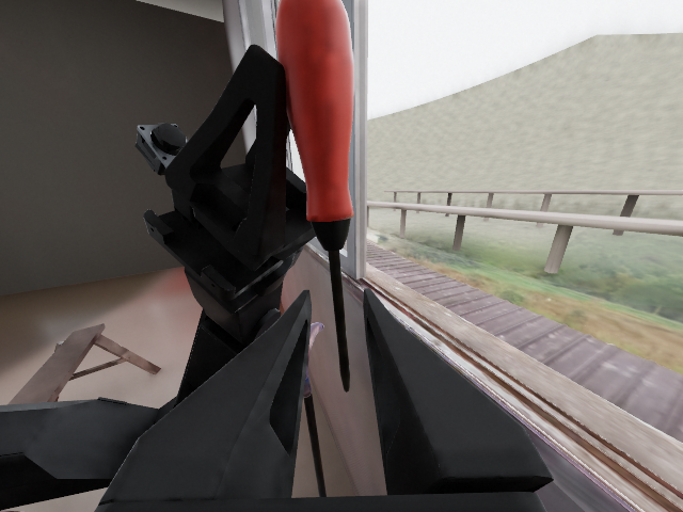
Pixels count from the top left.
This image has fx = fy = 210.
Point (355,70) vs the grey framed glass pane at pixel (265,18), which is nearer the lens? Reply in plain English. Going with point (355,70).
Find the depth of point (519,385). Measure in millimetres. Reply in plain English. It's 246 millimeters away.
What's the distance from my viewpoint to the wooden stool at pixel (48,383) in millimetres? Reply in plain English. I'd estimate 776 millimeters.
Work out how far point (552,468) is from the camera's viewpoint. Measure in millimetres. Reply in plain English. About 167 millimeters.
Is point (266,214) nearer to the point the photo was taken from than point (163,349)? Yes or no? Yes
